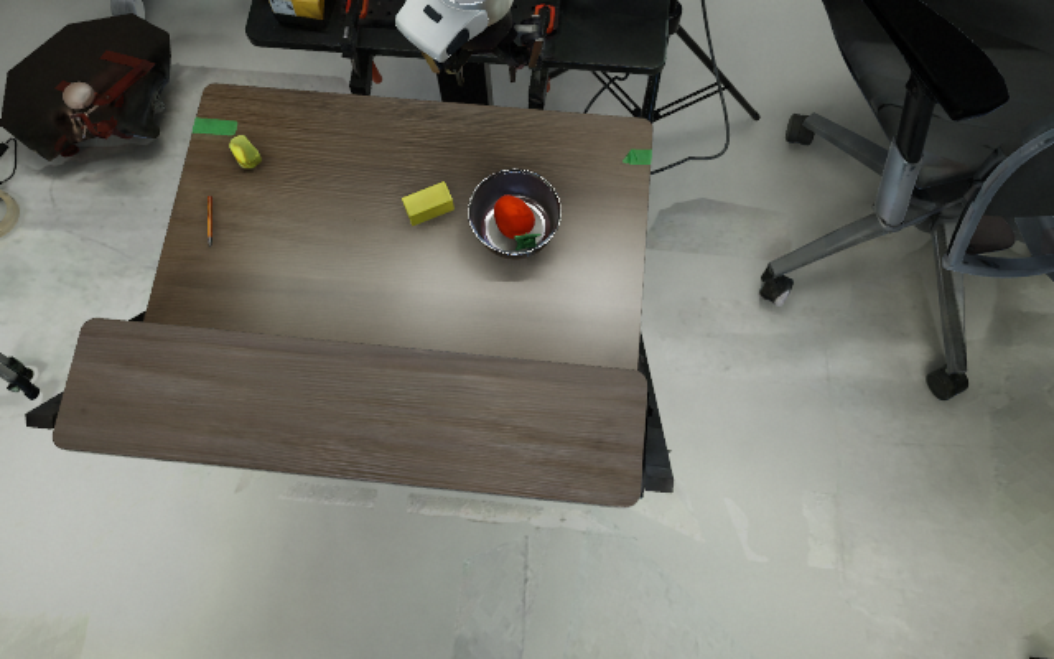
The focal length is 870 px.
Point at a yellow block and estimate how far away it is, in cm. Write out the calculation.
Location: (422, 210)
Opposite edges: (406, 212), (450, 194)
Span in the image = √((450 − 406)² + (212 − 194)²) = 48 px
True span ≈ 6.1 cm
Depth = focal length × true span / span in the image = 870 × 6.1 / 48 = 110.6 cm
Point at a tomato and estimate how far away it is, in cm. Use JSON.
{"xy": [506, 214], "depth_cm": 109.5}
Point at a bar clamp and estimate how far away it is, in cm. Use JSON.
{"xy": [348, 40], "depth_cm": 117.5}
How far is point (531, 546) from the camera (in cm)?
169.4
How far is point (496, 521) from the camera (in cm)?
170.9
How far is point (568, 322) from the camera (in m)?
1.09
